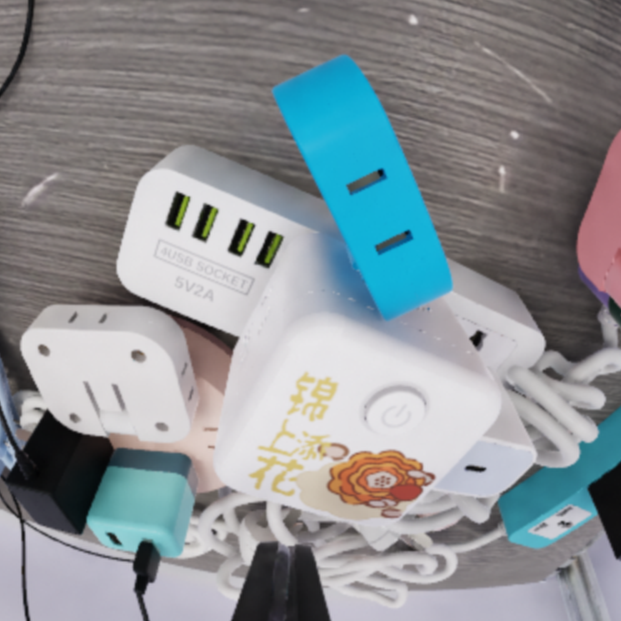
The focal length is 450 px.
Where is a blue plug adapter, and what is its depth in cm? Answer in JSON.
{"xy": [357, 162], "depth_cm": 7.7}
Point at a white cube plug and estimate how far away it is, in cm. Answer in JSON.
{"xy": [315, 422], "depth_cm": 9.3}
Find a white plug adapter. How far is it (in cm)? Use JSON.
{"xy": [82, 370], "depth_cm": 14.9}
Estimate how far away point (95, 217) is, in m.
0.171
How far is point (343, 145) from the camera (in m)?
0.076
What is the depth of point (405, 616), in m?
0.347
